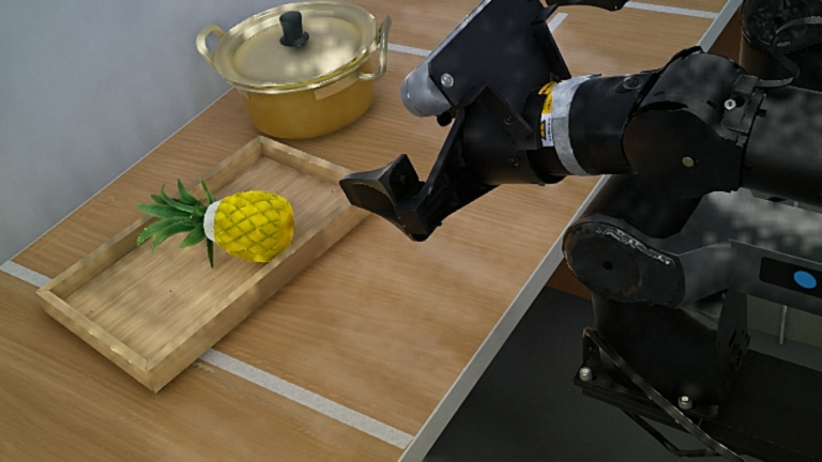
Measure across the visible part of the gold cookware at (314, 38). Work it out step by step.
Actual size ≈ 16.6 cm
Endpoints: (214, 63), (376, 23)
Size in pixels = √((376 − 214)² + (63 − 23)²) = 167 px
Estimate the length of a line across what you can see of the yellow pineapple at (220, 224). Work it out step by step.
Actual size ≈ 13.4 cm
Endpoints: (134, 205), (291, 241)
Size in pixels = √((291 − 134)² + (241 − 205)²) = 161 px
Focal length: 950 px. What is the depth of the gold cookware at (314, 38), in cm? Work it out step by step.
Depth = focal length × actual size / size in pixels = 950 × 16.6 / 167 = 94.4 cm
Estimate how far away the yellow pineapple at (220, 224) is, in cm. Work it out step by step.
Depth = focal length × actual size / size in pixels = 950 × 13.4 / 161 = 79.1 cm
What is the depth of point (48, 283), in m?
0.79
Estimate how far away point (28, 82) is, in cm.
82.7
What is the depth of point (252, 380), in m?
0.70
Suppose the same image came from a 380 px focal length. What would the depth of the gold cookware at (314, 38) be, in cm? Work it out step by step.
Depth = focal length × actual size / size in pixels = 380 × 16.6 / 167 = 37.8 cm
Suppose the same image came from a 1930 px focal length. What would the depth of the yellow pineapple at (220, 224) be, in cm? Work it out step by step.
Depth = focal length × actual size / size in pixels = 1930 × 13.4 / 161 = 160.6 cm
